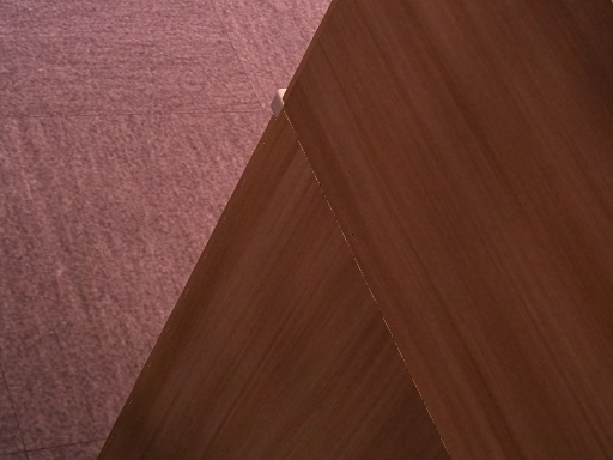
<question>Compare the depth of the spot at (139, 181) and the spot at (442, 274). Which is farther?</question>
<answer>spot at (139, 181)</answer>
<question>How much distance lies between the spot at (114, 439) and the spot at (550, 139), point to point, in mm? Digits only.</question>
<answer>738</answer>
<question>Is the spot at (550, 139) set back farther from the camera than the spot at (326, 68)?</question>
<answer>No.</answer>
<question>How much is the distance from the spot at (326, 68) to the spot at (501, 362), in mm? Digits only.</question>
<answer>270</answer>
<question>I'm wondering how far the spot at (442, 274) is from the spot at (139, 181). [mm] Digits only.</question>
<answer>1005</answer>
